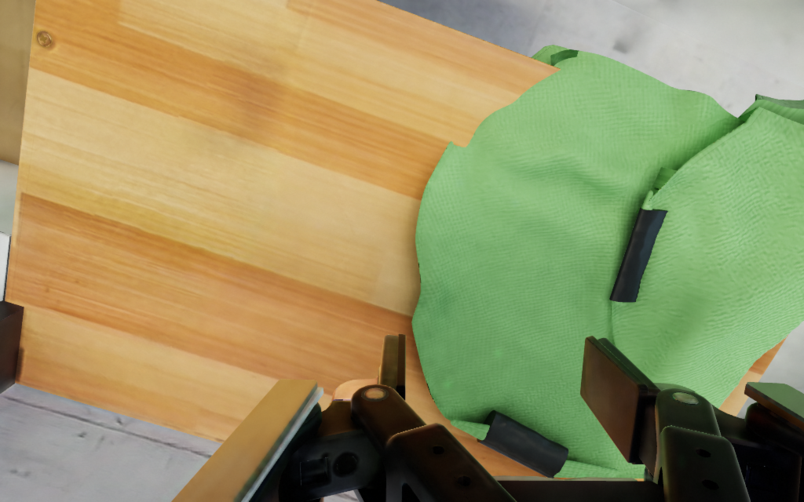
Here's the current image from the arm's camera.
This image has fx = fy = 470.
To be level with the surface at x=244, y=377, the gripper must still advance 8.5 centimetres.
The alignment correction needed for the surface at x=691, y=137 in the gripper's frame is 9.9 centimetres right and 7.4 centimetres up.
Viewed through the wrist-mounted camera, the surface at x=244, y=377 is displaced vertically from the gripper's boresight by 5.5 centimetres down.
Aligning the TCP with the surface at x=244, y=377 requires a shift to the left.
